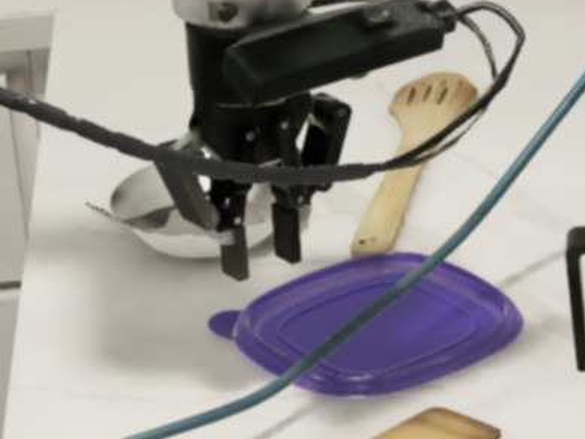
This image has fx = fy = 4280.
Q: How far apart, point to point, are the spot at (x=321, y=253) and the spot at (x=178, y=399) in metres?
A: I'd say 0.22 metres.
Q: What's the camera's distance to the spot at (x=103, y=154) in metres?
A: Somewhere near 3.10 metres.
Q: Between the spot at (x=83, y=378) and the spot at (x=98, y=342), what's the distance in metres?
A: Estimated: 0.05 metres.
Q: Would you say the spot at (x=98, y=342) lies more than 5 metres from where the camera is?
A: no
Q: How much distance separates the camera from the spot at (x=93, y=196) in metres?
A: 3.04 metres or so.
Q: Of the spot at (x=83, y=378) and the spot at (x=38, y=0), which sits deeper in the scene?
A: It's the spot at (x=38, y=0).
